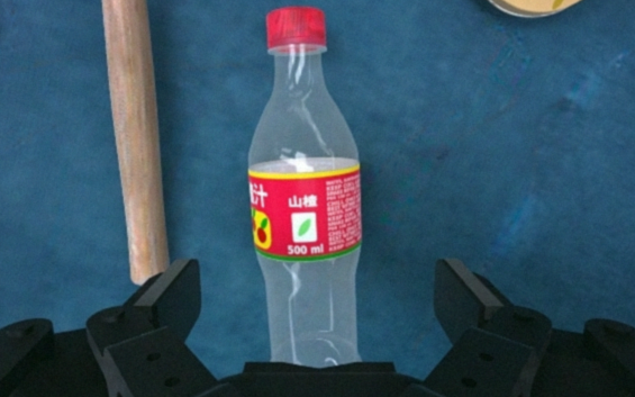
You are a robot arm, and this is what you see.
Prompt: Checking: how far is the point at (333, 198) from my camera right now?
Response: About 19.7 centimetres.

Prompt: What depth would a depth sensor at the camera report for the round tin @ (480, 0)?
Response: Close to 22.5 centimetres.

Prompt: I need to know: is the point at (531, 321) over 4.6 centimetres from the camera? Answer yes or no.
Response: Yes.

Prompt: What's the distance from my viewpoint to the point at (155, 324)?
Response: Roughly 10.5 centimetres from the viewpoint.

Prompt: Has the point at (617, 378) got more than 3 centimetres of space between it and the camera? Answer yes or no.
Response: Yes.

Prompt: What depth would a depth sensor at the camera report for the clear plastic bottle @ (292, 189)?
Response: Somewhere near 19.3 centimetres.

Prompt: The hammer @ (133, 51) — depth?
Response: It's roughly 19.9 centimetres from the lens.

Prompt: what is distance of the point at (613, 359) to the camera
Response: Close to 8.2 centimetres.

